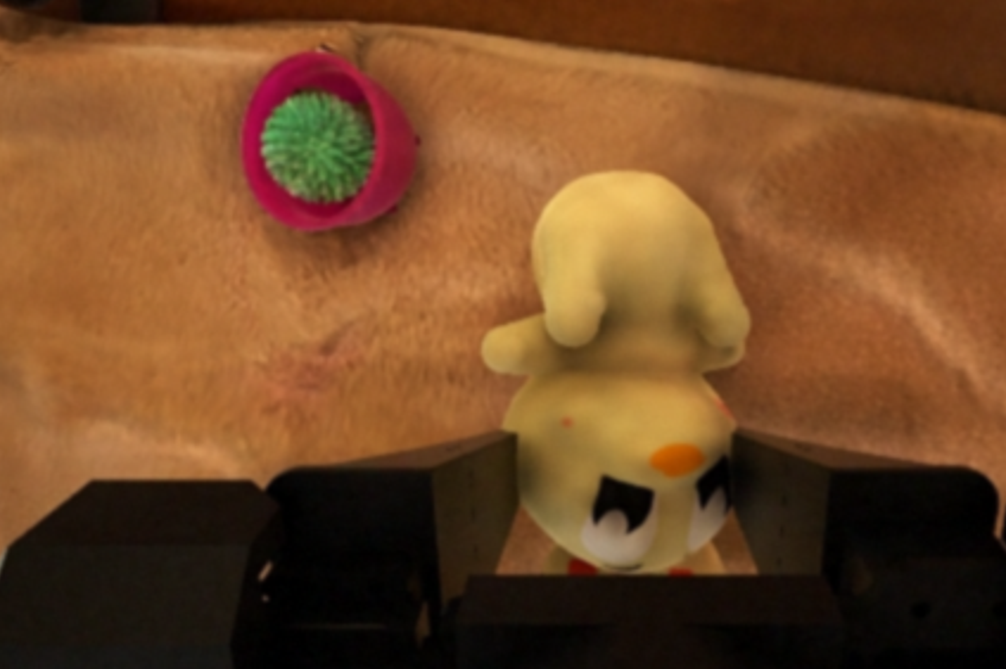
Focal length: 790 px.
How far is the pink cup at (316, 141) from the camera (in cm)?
27.2
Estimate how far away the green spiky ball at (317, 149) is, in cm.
26.8
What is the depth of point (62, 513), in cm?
11.6
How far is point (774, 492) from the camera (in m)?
0.159
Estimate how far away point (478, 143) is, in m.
0.279
